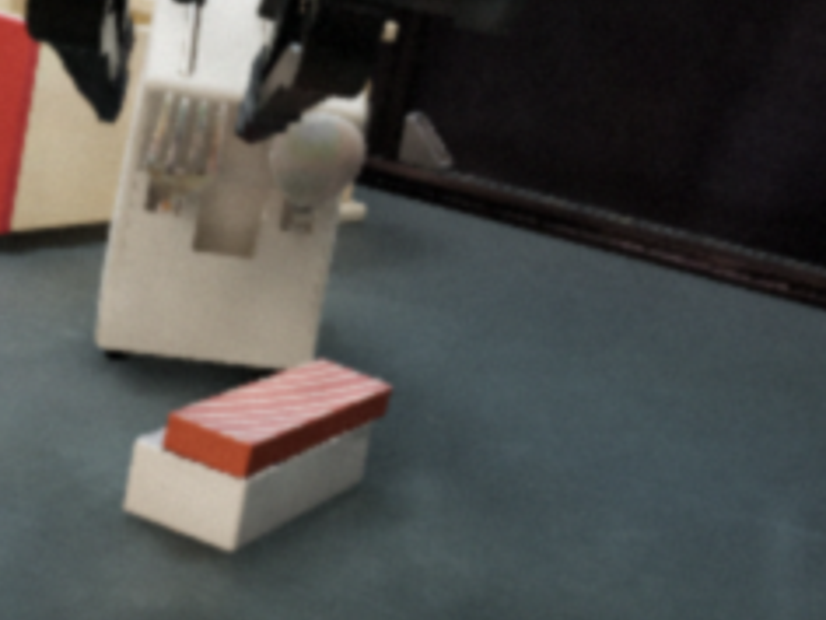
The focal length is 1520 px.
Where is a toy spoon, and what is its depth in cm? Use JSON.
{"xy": [334, 145], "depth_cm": 49.1}
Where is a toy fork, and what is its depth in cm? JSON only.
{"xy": [173, 190], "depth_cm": 50.3}
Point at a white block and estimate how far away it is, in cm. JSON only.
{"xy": [197, 509], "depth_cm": 39.5}
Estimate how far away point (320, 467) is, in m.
0.428
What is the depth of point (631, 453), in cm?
53.2
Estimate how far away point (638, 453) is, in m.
0.534
